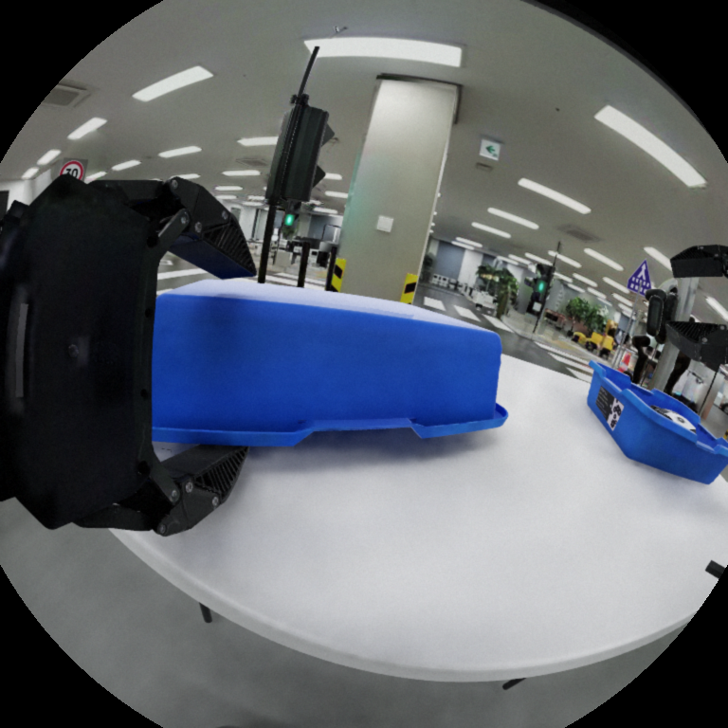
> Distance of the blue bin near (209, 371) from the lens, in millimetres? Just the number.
143
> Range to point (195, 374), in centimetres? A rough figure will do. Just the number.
14
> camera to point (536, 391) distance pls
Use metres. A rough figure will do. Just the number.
0.42
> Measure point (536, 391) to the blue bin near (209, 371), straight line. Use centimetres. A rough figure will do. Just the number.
47
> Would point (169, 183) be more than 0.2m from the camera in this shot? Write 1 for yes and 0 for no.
0
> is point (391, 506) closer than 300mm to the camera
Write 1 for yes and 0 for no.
1
